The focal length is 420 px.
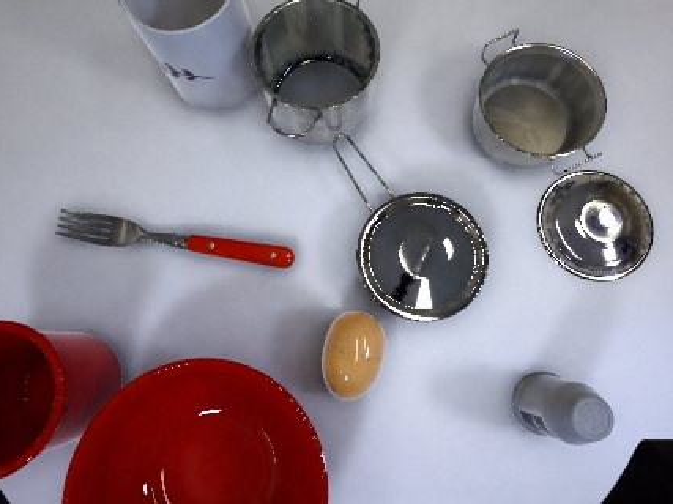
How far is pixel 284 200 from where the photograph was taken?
14.11 inches

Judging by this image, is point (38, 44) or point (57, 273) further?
point (38, 44)

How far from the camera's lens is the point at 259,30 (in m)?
0.315

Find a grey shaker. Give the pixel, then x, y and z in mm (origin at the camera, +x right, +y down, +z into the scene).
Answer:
(541,410), at (135, 104, 275)

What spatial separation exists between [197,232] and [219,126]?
0.097m

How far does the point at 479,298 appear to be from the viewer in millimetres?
336

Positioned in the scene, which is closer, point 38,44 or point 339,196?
point 339,196

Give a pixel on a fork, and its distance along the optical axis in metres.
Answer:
(286, 255), 0.335 metres

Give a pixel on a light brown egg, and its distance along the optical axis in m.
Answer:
(344, 381), 0.287 m

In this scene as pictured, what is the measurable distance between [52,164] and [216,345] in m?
0.217

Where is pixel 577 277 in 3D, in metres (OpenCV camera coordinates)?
(0.195, 0.021, 0.337)

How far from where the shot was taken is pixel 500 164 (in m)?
0.359

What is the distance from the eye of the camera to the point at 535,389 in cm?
29.4

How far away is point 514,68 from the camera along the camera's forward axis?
1.180 feet

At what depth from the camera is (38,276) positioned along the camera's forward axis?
35.2cm

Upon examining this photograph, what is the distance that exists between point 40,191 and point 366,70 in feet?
0.981

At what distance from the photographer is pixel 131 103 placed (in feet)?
1.253

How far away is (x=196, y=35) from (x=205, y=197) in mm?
126

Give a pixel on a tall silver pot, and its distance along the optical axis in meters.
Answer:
(334, 52), 0.377 meters

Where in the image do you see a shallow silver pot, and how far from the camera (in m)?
[538,87], 0.372 m

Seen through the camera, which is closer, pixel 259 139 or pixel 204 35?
pixel 204 35

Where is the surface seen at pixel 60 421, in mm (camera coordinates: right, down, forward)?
(-168, 103, 260)

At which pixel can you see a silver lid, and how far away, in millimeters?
(588, 211), 336 millimeters
